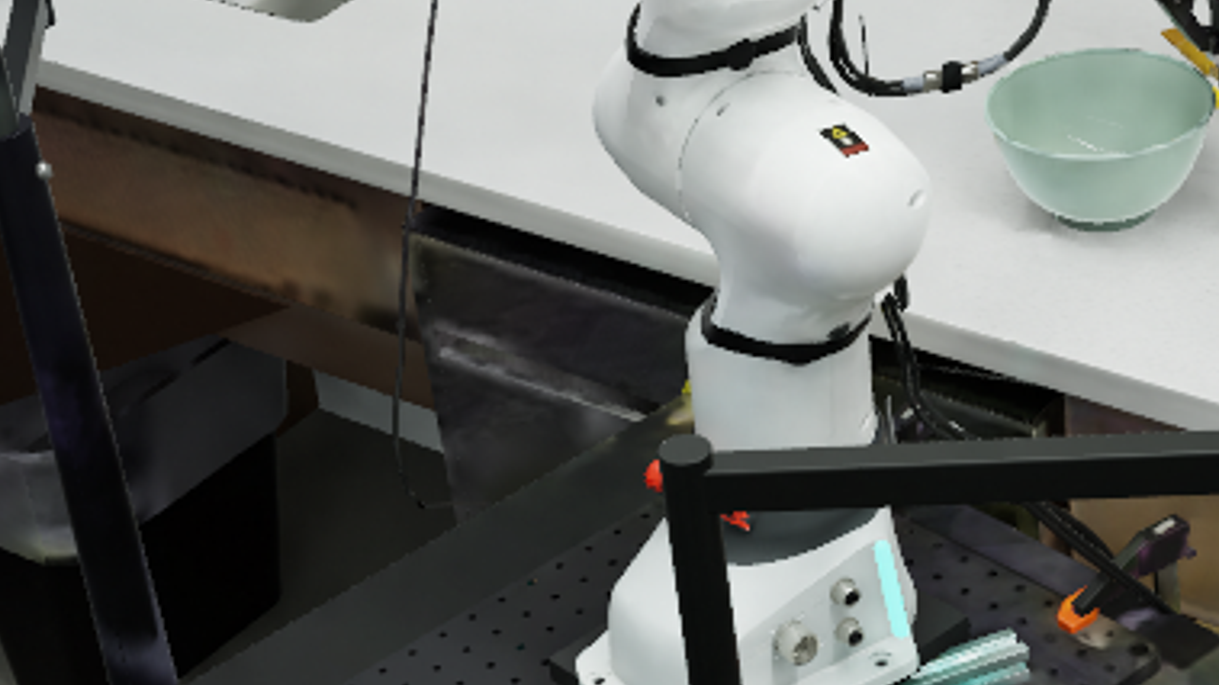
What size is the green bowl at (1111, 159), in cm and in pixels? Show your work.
Real size ≈ 14.7 cm
Edge pixels: (993, 139), (1202, 139)
Apparent size = 1202 - 993 = 209 px
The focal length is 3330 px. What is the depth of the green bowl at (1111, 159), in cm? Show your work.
Distance = focal length × real size / apparent size = 3330 × 14.7 / 209 = 234.2 cm
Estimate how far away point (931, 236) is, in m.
2.453
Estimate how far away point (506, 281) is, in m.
2.634
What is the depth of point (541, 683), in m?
2.148
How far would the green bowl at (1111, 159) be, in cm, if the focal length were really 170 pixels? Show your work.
Distance = focal length × real size / apparent size = 170 × 14.7 / 209 = 12.0 cm
